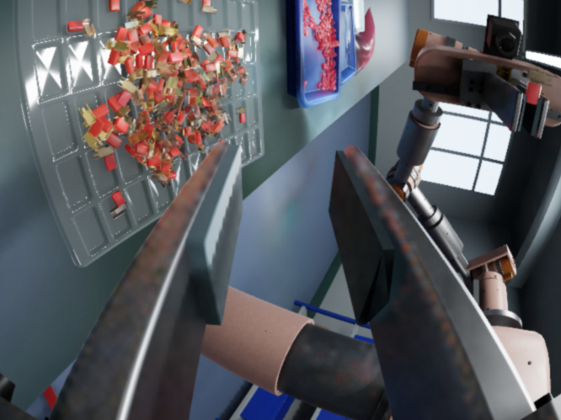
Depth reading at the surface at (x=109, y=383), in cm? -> Approx. 2.0 cm.
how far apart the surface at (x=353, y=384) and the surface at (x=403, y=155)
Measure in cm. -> Approx. 41.1 cm.
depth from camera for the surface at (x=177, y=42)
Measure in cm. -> Approx. 19.6 cm.
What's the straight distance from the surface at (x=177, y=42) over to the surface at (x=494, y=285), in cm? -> Approx. 75.3 cm.
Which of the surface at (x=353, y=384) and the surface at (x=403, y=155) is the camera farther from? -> The surface at (x=403, y=155).
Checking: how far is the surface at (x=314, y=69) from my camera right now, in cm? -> Approx. 44.0 cm.
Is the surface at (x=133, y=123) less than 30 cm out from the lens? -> Yes.
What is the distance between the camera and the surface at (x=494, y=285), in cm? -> Approx. 51.9 cm.
